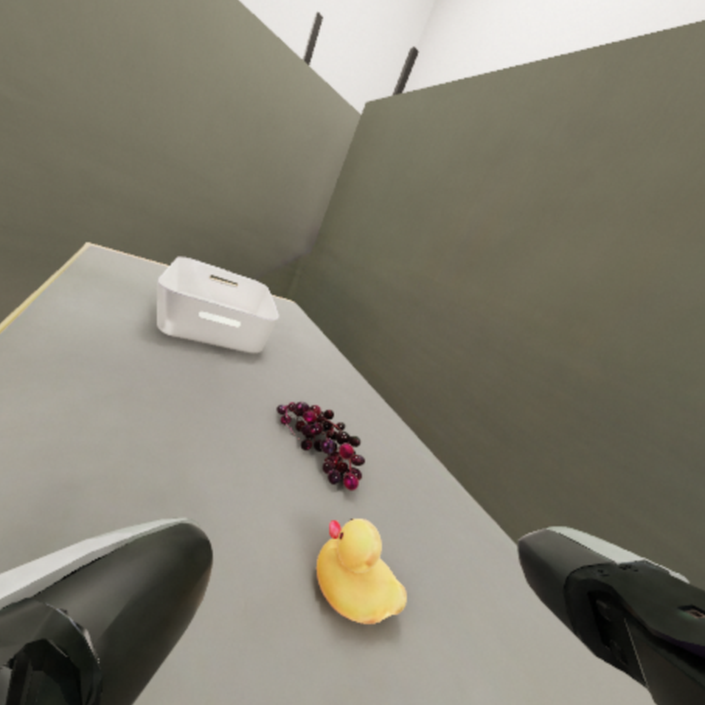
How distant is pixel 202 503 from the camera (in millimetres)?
252

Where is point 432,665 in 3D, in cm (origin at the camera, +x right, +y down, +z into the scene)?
(6.8, 26.6, 21.7)

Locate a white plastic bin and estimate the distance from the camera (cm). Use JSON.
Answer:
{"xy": [185, 291], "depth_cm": 69.1}

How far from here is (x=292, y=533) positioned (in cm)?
26.5

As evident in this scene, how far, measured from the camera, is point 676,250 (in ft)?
1.50

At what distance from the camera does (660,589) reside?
49mm

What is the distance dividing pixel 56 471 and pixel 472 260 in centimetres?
81.5

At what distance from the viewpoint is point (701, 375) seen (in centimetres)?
41.6

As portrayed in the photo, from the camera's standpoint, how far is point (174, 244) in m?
1.13

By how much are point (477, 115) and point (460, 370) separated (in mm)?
673

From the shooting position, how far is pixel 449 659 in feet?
0.74

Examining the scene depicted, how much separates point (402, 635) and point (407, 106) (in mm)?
1313

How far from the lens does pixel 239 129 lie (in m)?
1.07

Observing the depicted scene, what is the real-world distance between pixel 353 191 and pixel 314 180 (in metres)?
0.28

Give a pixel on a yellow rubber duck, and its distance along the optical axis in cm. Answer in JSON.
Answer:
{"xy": [361, 583], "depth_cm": 22.1}

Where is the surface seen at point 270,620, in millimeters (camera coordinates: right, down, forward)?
(-64, 209, 197)

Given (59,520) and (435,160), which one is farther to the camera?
(435,160)

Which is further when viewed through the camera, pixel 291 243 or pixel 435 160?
pixel 291 243

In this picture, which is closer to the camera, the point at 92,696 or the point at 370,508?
the point at 92,696
